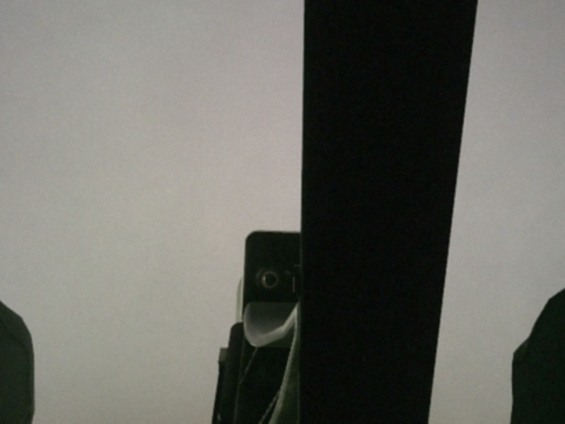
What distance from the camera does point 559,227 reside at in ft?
1.933

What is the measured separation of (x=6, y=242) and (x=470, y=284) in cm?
34.4

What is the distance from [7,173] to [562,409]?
0.630 m

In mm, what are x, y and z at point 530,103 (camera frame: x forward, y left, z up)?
(585, -167, 74)

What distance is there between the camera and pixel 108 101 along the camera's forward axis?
638 millimetres

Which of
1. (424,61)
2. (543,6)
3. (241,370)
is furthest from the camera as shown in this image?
(543,6)

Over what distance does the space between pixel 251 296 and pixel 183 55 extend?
1.010 ft

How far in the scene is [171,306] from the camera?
644 mm

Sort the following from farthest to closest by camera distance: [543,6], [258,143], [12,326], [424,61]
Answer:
1. [258,143]
2. [543,6]
3. [12,326]
4. [424,61]

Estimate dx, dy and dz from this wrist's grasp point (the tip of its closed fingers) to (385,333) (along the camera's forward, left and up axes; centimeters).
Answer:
(-5.0, -0.6, 0.3)

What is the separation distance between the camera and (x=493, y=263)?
599 millimetres

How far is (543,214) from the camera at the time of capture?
0.590 meters

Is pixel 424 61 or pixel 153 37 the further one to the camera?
pixel 153 37

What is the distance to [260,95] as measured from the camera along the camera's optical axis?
61.7cm

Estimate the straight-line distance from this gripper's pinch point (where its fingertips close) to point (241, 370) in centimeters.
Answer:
22.5

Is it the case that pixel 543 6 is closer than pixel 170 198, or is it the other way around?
pixel 543 6

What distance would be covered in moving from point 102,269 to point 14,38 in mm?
181

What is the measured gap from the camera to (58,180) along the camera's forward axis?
650mm

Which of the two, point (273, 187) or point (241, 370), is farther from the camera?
point (273, 187)

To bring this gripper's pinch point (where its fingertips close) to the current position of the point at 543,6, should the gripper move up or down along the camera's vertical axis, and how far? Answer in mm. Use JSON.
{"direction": "up", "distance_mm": 146}

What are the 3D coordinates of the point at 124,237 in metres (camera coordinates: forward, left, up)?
(0.646, 0.116, -0.019)

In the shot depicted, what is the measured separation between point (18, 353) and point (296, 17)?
1.787 ft

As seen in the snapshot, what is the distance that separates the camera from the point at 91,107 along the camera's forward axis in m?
0.640

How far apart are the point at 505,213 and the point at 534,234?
0.081 ft

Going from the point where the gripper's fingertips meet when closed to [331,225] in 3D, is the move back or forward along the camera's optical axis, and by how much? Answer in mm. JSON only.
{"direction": "back", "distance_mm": 52}

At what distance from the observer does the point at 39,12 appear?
2.101 ft

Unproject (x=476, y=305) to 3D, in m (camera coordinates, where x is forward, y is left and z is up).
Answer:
(0.604, -0.135, -0.065)
